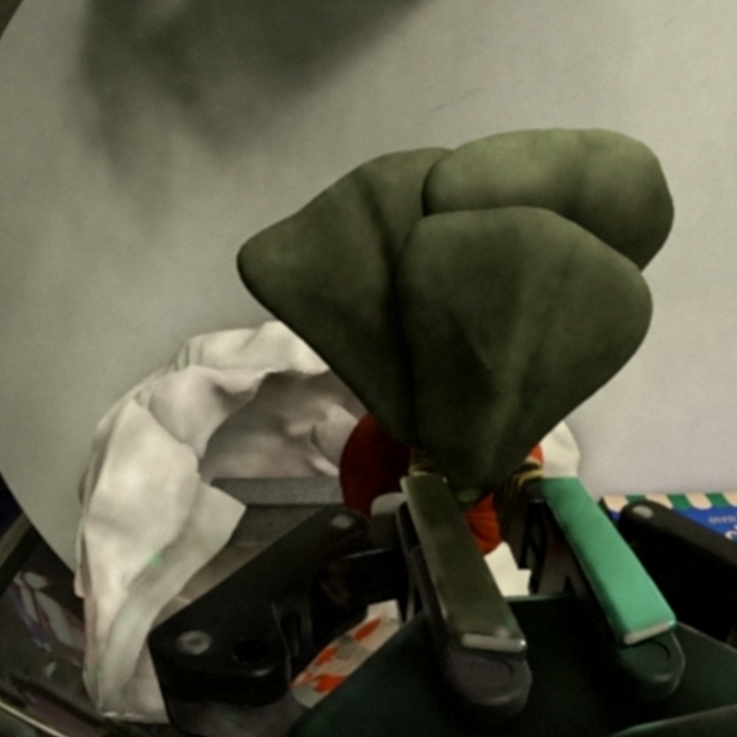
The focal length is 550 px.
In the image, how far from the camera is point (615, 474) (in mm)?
401

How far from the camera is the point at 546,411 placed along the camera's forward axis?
0.418 ft

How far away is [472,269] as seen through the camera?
0.11 metres

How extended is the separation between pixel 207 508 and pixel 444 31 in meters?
0.32

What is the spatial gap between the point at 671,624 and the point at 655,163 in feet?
0.34

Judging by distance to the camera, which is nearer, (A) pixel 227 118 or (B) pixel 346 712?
(B) pixel 346 712

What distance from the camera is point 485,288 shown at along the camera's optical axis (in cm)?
11.3

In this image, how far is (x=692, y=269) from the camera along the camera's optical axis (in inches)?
12.79

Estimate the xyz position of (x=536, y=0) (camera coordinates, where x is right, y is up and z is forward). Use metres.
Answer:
(0.099, 0.213, 0.263)

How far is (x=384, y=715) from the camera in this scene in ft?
0.22

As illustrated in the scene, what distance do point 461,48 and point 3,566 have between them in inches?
75.80

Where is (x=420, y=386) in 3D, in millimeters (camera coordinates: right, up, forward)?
(12, -4, 133)

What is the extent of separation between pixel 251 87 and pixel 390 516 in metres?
0.28

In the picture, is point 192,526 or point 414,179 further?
point 192,526

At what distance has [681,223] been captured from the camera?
31.2cm

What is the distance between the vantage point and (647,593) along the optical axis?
0.259 feet

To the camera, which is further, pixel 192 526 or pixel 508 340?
pixel 192 526
